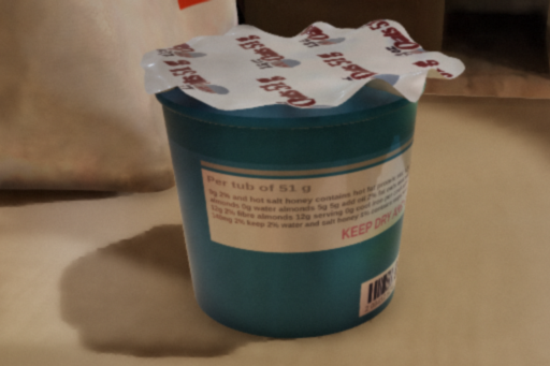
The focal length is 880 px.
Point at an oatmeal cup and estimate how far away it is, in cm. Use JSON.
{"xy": [285, 206], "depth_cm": 26.2}
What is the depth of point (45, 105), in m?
0.365
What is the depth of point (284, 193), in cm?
26.0
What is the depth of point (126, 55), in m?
0.372
